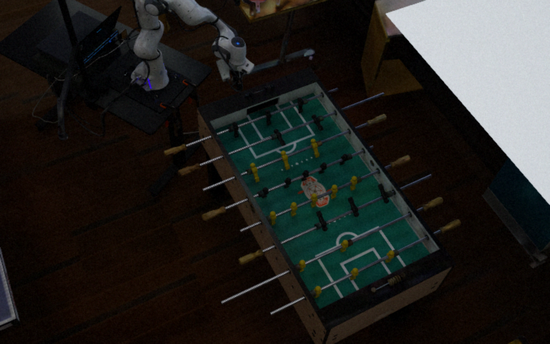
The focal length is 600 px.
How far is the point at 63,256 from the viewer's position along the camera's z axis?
3.738 meters

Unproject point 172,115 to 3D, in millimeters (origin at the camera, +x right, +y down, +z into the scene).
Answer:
(-595, -325, 3480)

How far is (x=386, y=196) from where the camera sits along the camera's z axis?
3.133m

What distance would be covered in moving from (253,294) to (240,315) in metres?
0.152

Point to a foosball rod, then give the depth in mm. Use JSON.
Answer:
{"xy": [319, 289], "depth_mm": 2799}

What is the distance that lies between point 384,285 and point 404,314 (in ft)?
2.610

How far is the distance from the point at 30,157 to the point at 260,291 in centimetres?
185.3

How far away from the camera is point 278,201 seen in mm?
3185

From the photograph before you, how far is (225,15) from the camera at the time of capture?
502.1 cm

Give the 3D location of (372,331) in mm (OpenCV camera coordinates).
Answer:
(581, 947, 3575)

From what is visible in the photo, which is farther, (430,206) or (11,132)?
(11,132)

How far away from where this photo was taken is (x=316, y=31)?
4972 mm

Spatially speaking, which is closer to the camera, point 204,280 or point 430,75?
point 204,280

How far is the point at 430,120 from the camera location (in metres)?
4.505

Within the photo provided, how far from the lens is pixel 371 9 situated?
479.0 cm

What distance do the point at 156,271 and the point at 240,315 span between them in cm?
59.1

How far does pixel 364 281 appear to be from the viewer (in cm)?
295.5

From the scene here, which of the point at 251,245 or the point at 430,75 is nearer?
the point at 251,245
